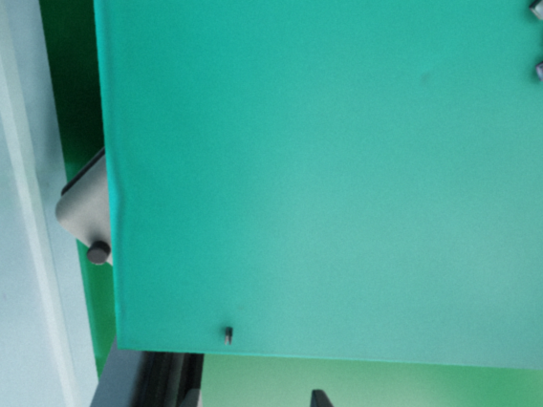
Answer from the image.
Q: The spot at x=419, y=47 closer than 5 cm to the fingertips? (yes/no)
A: no
Q: Am I, at my fingertips, closer than 3 cm to the spot at x=253, y=262? (yes/no)
A: no
